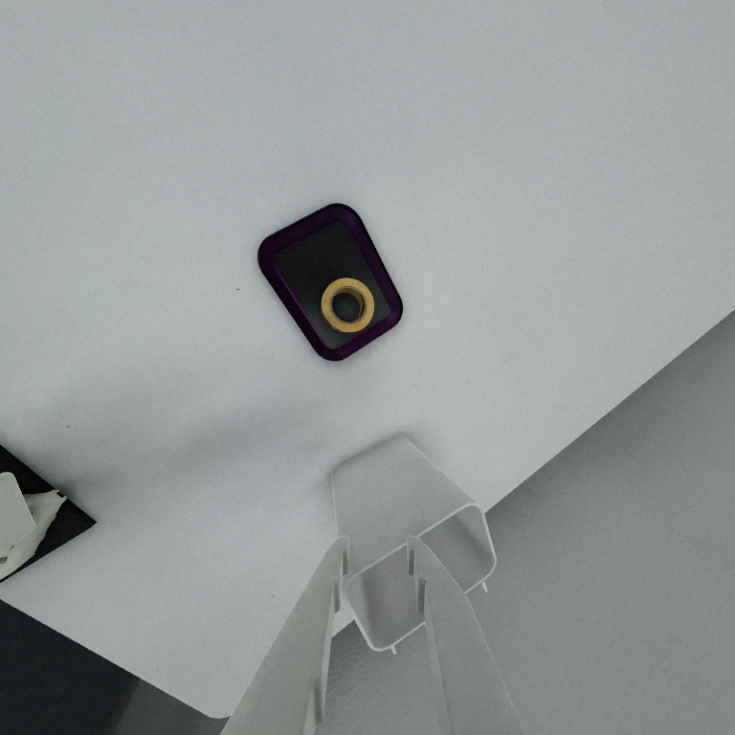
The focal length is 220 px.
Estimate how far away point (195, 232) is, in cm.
15.5
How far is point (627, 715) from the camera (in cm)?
16.8
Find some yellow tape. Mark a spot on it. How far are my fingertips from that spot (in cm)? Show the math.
Where the fingertips would meet: pixel (384, 537), depth ~ 8.8 cm
Yellow tape: pixel (367, 313), depth ~ 17.5 cm
Ahead = object depth - fingertip depth = 17.5 - 8.8 = 8.7 cm
Right of the fingertips ~ -0.7 cm
Down from the fingertips ~ -11.4 cm
Total distance = sqrt(ahead**2 + right**2 + down**2) = sqrt(8.7**2 + (-0.7)**2 + (-11.4)**2) = 14.4 cm
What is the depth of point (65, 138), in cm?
13.1
